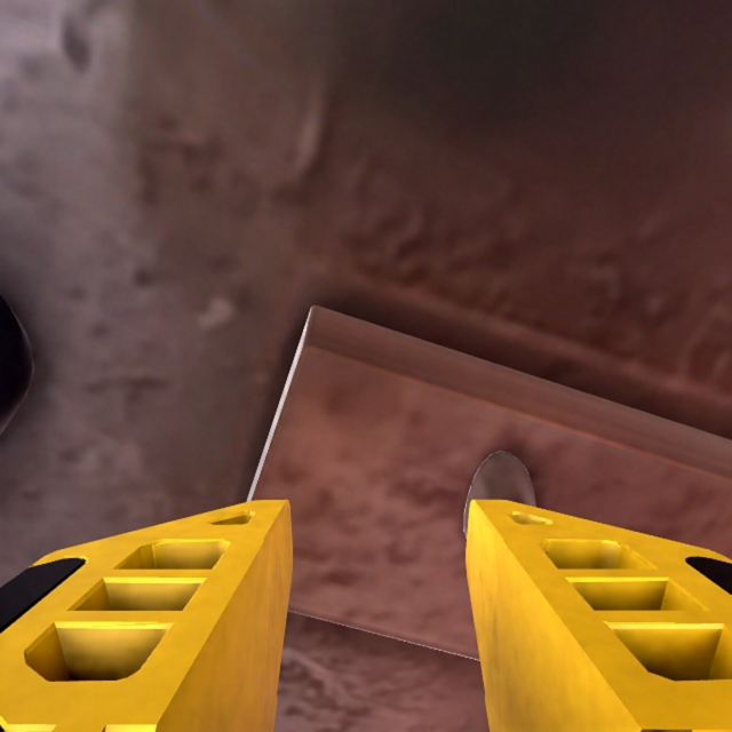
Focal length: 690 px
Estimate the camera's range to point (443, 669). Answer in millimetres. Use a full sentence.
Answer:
Point (443, 669) appears at a camera distance of 250 mm.
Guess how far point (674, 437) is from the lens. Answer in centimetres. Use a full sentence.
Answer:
In camera coordinates, point (674, 437) has a depth of 19.4 cm.
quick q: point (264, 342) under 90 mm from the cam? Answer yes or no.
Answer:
no
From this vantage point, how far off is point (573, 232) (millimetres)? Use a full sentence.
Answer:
From the lens, point (573, 232) is about 183 mm away.
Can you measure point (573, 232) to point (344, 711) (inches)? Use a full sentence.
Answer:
The straight-line distance between point (573, 232) and point (344, 711) is 7.6 in.
